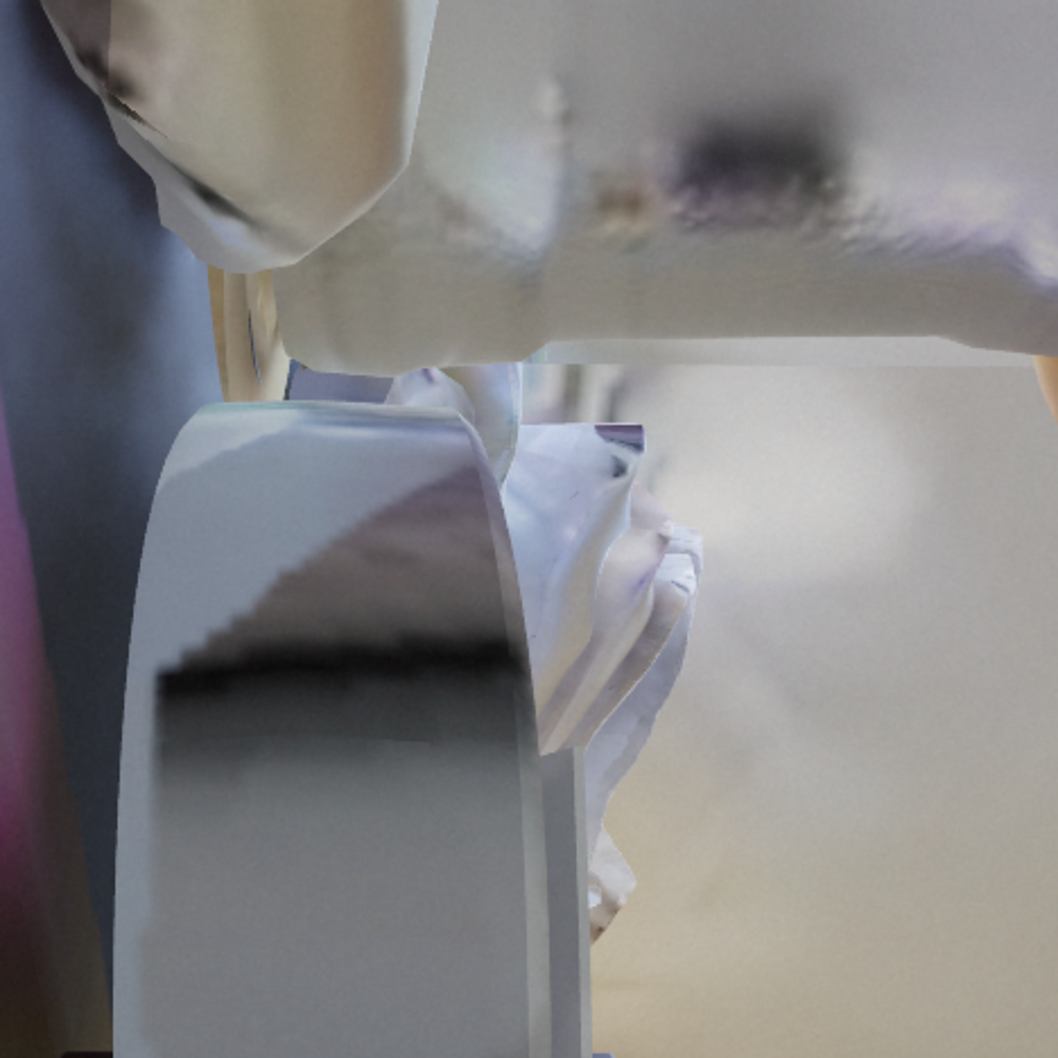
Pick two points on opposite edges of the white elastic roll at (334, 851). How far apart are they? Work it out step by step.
Actual span ~ 3.1 cm
Edge pixels: (115, 851), (587, 851)
Apparent span = 587 - 115 = 472 px
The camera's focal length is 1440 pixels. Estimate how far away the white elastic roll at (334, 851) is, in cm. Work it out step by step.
Depth = focal length * actual span / apparent span = 1440 * 3.1 / 472 = 9.5 cm
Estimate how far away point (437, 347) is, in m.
0.25
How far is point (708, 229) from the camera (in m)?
0.23
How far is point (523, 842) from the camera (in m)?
0.09
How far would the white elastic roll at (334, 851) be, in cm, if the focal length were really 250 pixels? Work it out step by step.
Depth = focal length * actual span / apparent span = 250 * 3.1 / 472 = 1.6 cm
